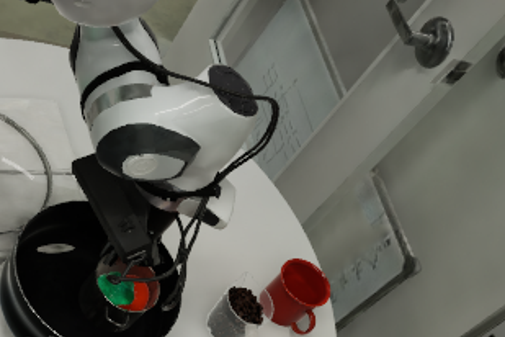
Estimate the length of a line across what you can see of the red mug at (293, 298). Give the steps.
True size: about 11.2 cm
Edge pixels: (280, 325), (311, 263)
Apparent size = sqrt((311 - 280)^2 + (325 - 263)^2) = 69 px
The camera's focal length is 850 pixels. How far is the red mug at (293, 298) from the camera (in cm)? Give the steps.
Depth = focal length * true size / apparent size = 850 * 11.2 / 69 = 138.0 cm
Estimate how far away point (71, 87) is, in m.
1.461
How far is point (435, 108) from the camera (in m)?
1.829
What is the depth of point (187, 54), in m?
2.487
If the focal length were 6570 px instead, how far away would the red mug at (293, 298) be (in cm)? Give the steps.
Depth = focal length * true size / apparent size = 6570 * 11.2 / 69 = 1066.4 cm
